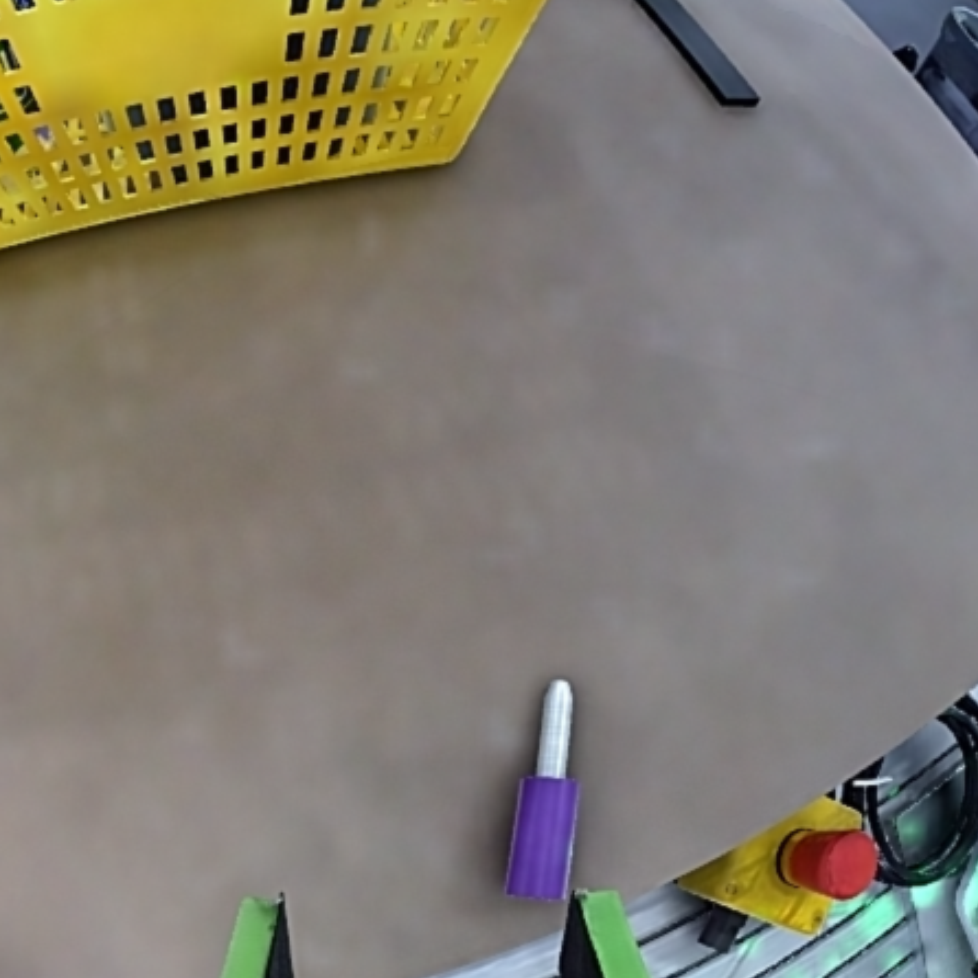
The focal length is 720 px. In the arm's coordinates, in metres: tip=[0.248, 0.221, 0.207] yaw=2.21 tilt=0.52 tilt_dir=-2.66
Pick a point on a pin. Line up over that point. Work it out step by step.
Pin: pixel (547, 860)
Spot straight below the gripper: (380, 844)
Error right in the picture ≈ 0.051 m
Error up in the picture ≈ -0.005 m
Picture right, in the arm's axes = (cos(yaw), sin(yaw)) = (cos(2.21), sin(2.21)) = (-0.597, 0.803)
Picture up, in the arm's axes = (-sin(yaw), cos(yaw)) = (-0.803, -0.597)
Move = error right · picture right + error up · picture up = 0.051 · (-0.597, 0.803) + (-0.005) · (-0.803, -0.597) = (-0.026, 0.044) m
New position = tip + move = (0.248, 0.221) + (-0.026, 0.044) = (0.222, 0.265) m
Distance to move = √((-0.026)² + 0.044²) = 0.051 m
Lined up to begin with (within 0.02 m)? 0.051 ≥ 0.02, so no
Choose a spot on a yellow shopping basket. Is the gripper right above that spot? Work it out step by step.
Yellow shopping basket: pixel (185, 29)
Spot straight below the gripper: (380, 844)
Error right in the picture ≈ -0.078 m
Error up in the picture ≈ 0.254 m
Picture right, in the arm's axes = (cos(yaw), sin(yaw)) = (cos(2.21), sin(2.21)) = (-0.597, 0.803)
Picture up, in the arm's axes = (-sin(yaw), cos(yaw)) = (-0.803, -0.597)
Move = error right · picture right + error up · picture up = -0.078 · (-0.597, 0.803) + 0.254 · (-0.803, -0.597) = (-0.157, -0.214) m
New position = tip + move = (0.248, 0.221) + (-0.157, -0.214) = (0.091, 0.007) m
Distance to move = √((-0.157)² + (-0.214)²) = 0.265 m
Lined up (within 0.02 m)? 0.265 ≥ 0.02, so no
